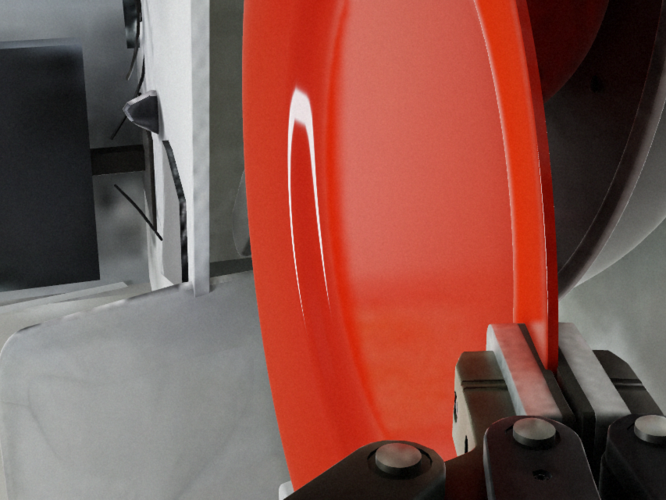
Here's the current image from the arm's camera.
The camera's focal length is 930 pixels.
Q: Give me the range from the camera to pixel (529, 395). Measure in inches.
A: 5.4 in
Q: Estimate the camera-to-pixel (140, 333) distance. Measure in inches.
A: 63.2 in
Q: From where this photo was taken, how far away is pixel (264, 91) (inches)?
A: 14.1 in
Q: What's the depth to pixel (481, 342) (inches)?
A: 8.6 in
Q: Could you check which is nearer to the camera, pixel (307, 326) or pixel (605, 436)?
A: Pixel (605, 436)
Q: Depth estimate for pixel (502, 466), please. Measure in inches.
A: 4.5 in
